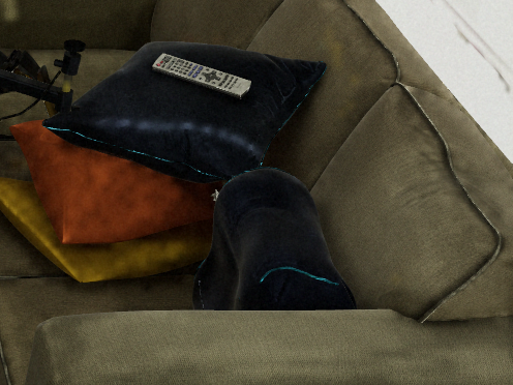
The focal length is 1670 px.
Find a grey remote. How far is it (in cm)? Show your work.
Location: (218, 79)
Endpoints: (156, 60), (248, 91)
Size in the image = sqrt((248 - 156)^2 + (91 - 60)^2) = 97 px
Real size: about 19.4 cm
Depth = focal length * real size / size in the image = 1670 * 19.4 / 97 = 334.0 cm
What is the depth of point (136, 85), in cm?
318.9
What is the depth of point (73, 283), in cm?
312.9
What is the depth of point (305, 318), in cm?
258.9
